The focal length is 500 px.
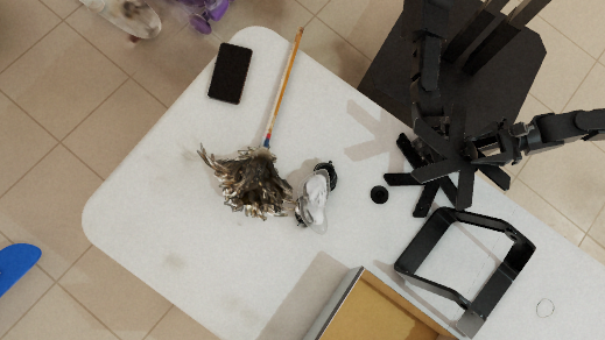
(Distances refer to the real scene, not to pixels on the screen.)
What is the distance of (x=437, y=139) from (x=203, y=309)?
0.683 m

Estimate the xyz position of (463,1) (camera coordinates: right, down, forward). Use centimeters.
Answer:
(67.2, -70.5, 208.2)

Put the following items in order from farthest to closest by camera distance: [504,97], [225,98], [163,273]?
[504,97] > [225,98] > [163,273]

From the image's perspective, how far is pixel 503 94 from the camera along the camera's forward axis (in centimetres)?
199.4

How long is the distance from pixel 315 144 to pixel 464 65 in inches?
37.93

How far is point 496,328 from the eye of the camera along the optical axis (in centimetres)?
127.3

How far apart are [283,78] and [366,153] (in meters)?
0.301

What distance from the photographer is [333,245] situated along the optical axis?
127.2cm

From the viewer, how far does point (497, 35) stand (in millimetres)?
1733

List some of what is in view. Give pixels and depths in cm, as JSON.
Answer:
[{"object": "feather duster", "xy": [248, 186], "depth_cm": 119.6}]

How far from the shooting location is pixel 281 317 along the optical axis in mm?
1212

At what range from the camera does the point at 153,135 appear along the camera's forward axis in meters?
1.282

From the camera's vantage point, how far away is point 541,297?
4.296 feet

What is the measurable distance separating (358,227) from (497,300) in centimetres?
39.9

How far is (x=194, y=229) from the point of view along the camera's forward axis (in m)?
1.236

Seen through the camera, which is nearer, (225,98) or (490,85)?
(225,98)

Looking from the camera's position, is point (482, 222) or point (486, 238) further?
point (486, 238)

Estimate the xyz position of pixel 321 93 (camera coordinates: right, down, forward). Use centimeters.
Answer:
(5.1, -21.1, 137.3)
